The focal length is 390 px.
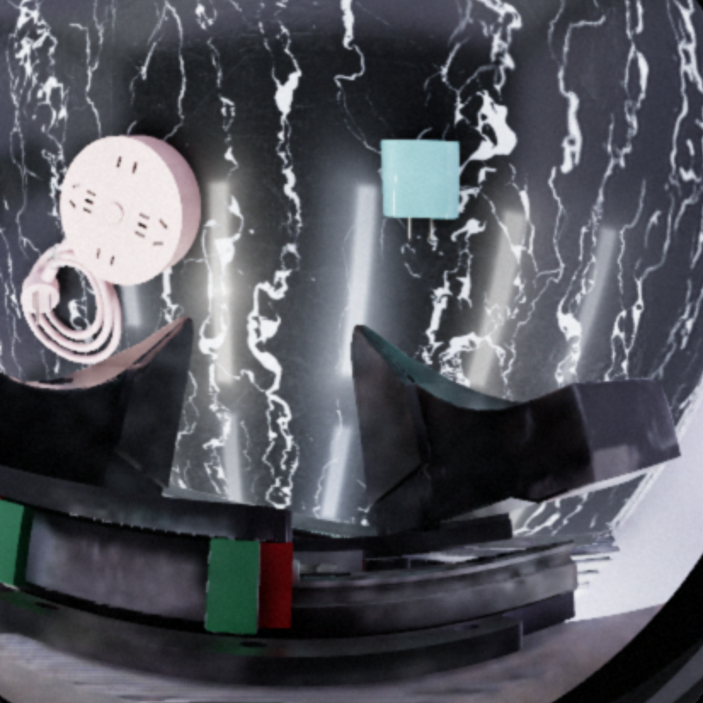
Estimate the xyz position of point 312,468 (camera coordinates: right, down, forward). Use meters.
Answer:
(-0.032, 0.103, 0.328)

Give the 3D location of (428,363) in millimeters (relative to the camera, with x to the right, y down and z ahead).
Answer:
(54, 9, 271)

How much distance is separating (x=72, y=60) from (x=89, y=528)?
318 millimetres

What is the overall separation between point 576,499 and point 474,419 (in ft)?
1.20

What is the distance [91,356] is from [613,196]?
1.398ft

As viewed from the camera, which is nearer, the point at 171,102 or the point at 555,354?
the point at 171,102

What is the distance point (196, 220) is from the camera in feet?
0.73

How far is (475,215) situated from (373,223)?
0.06m

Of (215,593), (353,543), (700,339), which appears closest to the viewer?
(215,593)

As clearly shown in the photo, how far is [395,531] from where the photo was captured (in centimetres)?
10.5

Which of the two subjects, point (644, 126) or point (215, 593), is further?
point (644, 126)

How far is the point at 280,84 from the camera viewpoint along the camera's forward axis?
187 mm

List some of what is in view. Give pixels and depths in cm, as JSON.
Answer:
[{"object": "pink round power strip", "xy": [106, 228], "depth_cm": 20.4}, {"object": "teal usb charger", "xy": [429, 162], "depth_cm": 18.3}]

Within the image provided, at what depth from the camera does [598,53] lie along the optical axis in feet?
0.53

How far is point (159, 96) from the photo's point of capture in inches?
7.41

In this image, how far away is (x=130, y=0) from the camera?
150mm

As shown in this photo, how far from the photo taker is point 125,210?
198 millimetres

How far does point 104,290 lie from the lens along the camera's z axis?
24.3cm
